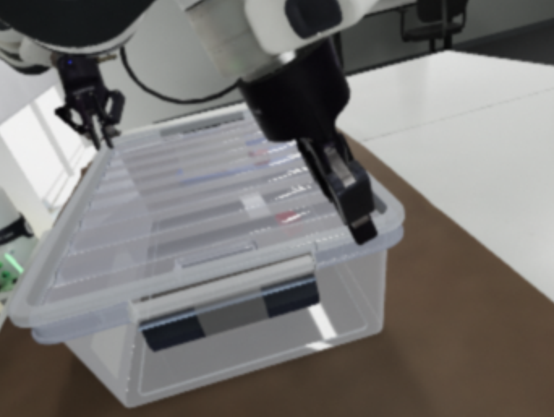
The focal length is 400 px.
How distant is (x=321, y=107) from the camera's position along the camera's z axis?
0.289m

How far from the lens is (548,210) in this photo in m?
0.657

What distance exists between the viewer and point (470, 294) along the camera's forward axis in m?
0.520

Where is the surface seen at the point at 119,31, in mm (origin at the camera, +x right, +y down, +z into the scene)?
(-82, -89, 234)

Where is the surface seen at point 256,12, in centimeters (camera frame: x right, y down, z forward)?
(-0.9, -10.7, 24.9)

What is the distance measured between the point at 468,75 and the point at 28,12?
1.528 m

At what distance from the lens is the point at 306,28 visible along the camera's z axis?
0.803 feet

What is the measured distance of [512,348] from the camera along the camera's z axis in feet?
1.414

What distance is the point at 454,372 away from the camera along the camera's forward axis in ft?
1.376

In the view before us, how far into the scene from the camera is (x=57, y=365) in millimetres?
570

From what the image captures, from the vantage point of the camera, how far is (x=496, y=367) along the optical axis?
41.3 centimetres

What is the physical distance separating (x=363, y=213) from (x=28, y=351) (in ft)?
1.917

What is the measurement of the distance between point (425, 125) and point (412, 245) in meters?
0.575
